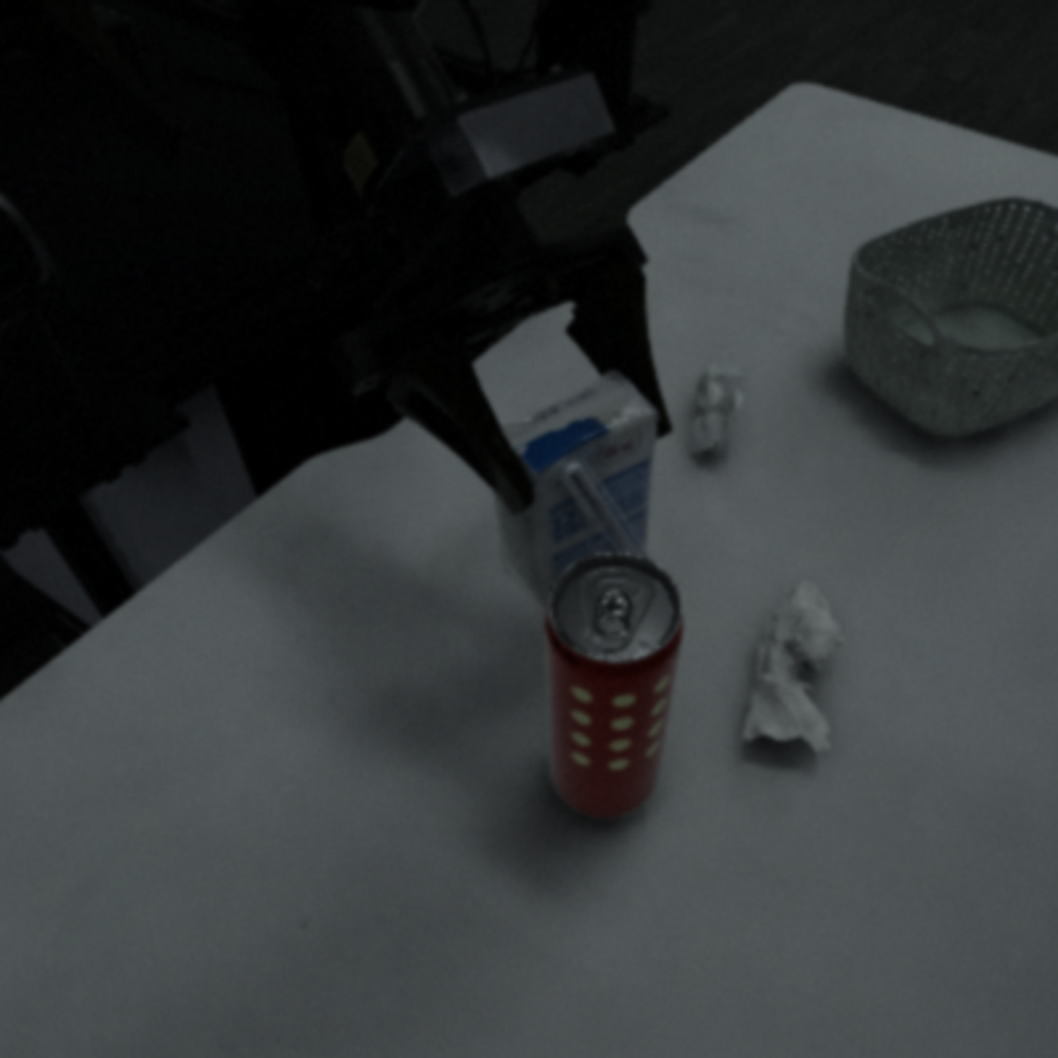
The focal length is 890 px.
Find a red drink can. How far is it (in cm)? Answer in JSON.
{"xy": [588, 736], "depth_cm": 38.3}
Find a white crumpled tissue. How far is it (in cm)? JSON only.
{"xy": [776, 696], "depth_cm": 47.7}
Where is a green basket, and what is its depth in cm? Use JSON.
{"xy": [998, 345], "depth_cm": 74.1}
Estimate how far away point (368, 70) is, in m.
0.352
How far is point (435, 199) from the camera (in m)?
0.349
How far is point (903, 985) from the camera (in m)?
0.409
